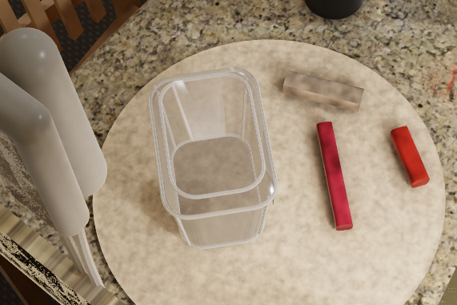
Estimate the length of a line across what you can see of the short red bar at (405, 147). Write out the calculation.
True size ≈ 6.9 cm
Edge pixels: (397, 128), (421, 185)
Apparent size = sqrt((421 - 397)^2 + (185 - 128)^2) = 62 px
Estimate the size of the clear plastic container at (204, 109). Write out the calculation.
True size ≈ 18.7 cm
Edge pixels: (201, 71), (227, 245)
Apparent size = sqrt((227 - 201)^2 + (245 - 71)^2) = 176 px
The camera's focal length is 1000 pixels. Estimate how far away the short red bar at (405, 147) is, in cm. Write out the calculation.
Distance from the camera = focal length * true size / apparent size = 1000 * 6.9 / 62 = 111.3 cm
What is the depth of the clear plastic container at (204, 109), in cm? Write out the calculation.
Distance from the camera = focal length * true size / apparent size = 1000 * 18.7 / 176 = 106.2 cm
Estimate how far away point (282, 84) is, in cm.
115.0
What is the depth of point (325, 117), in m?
1.129
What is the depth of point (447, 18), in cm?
118.1
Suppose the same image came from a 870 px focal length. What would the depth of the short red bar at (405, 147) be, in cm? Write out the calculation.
Distance from the camera = focal length * true size / apparent size = 870 * 6.9 / 62 = 96.8 cm
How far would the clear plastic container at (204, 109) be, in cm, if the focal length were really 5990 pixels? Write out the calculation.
Distance from the camera = focal length * true size / apparent size = 5990 * 18.7 / 176 = 636.4 cm
